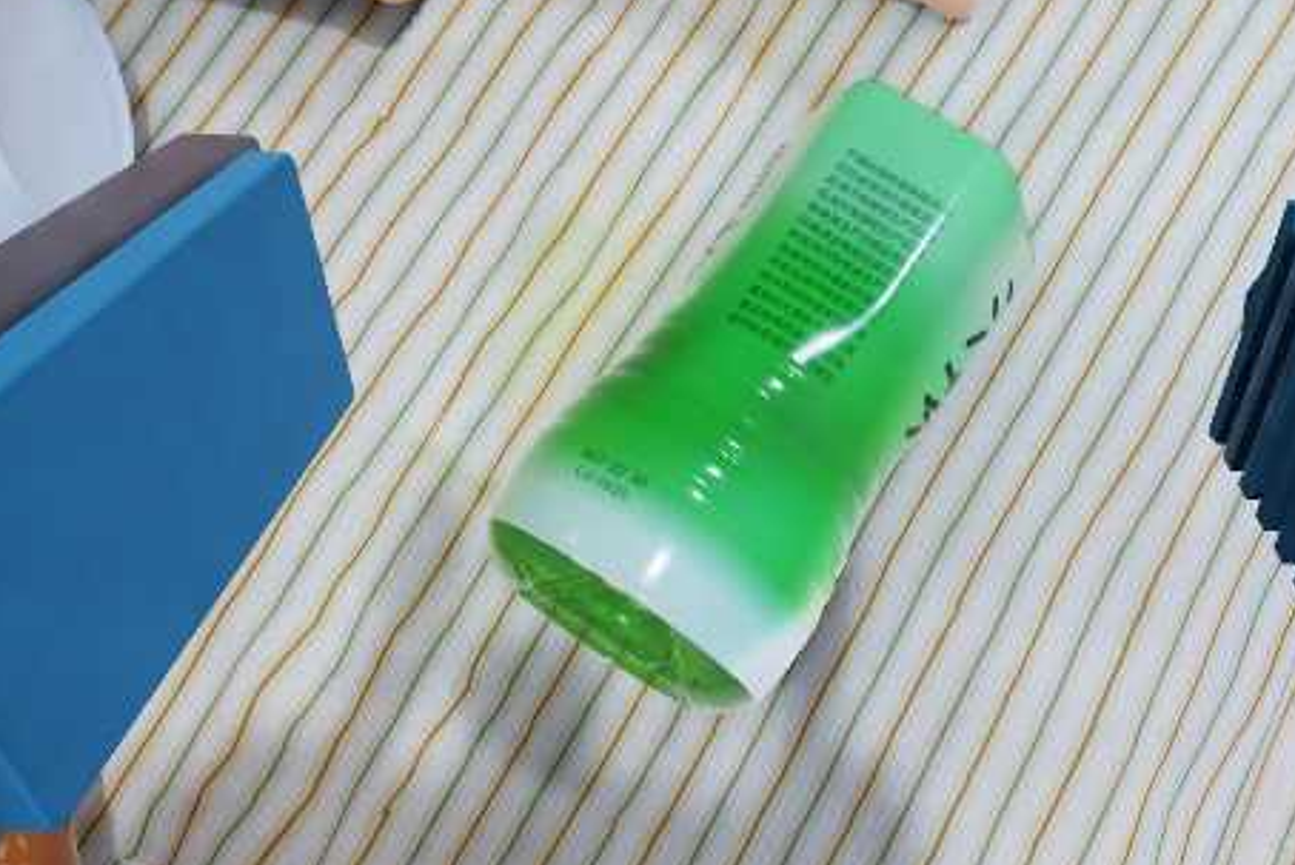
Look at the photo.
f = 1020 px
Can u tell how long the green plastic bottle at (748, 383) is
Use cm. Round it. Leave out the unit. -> 12
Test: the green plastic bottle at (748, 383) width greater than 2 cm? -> yes
